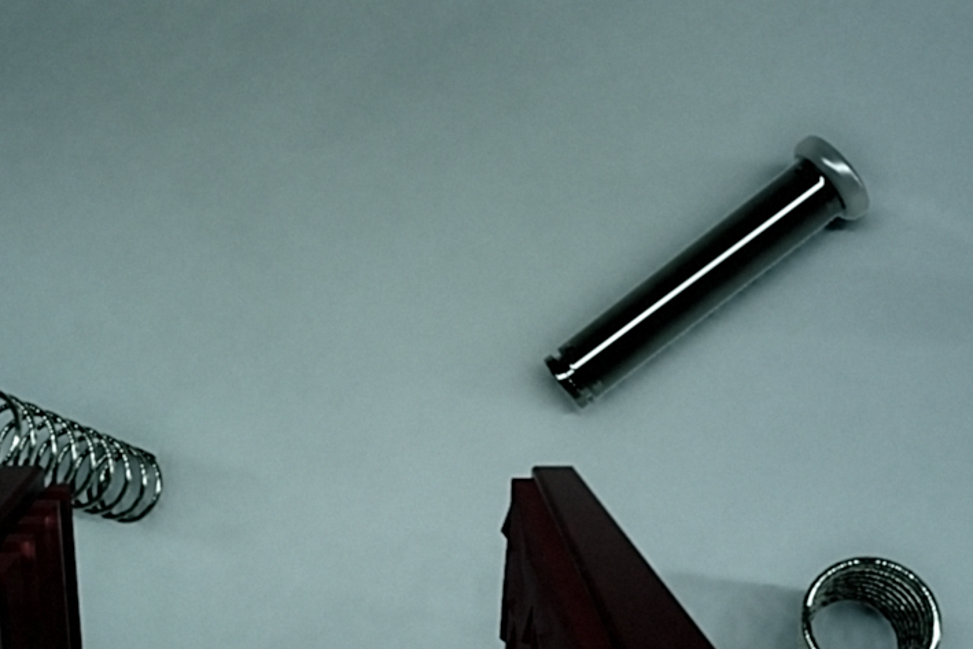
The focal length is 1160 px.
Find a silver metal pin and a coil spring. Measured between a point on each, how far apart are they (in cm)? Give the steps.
Silver metal pin: at (659, 323), depth ~ 20.0 cm
Coil spring: at (28, 406), depth ~ 20.5 cm
Offset across the image ~ 11.2 cm
Depth offset = 20.5 - 20.0 = 0.5 cm
Distance = sqrt(offset across the image**2 + depth offset**2) = sqrt(11.2**2 + 0.5**2) = 11.2 cm
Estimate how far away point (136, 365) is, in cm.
24.9
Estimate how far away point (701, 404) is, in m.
0.206
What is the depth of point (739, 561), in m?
0.198
